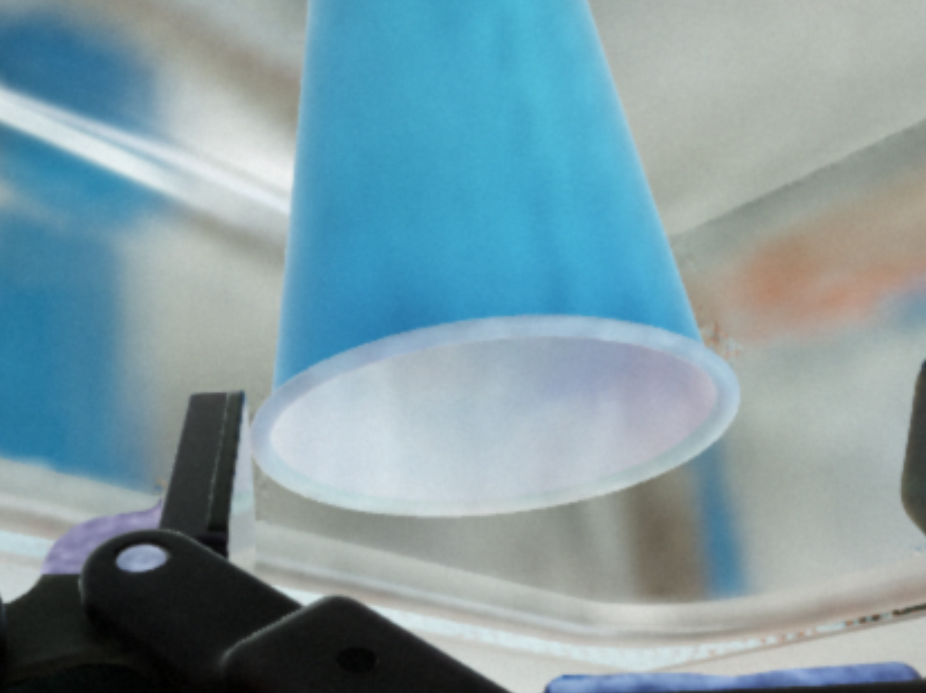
Question: Closer to the TCP: the surface at (28, 555) or the blue cup at pixel (512, 229)? Answer in JSON.
Answer: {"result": "blue cup at pixel (512, 229)"}

Question: How far forward until the jaws are level with the surface at (328, 28) (cm)? Answer in JSON.
Answer: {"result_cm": 10.0}

Question: Distance of the surface at (344, 167) from the gripper fingertips (cm)? Answer in JSON.
Answer: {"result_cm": 7.3}

Question: Is the arm lined up on the surface at (328, 28), give or take 3cm? Answer in JSON.
Answer: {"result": false}

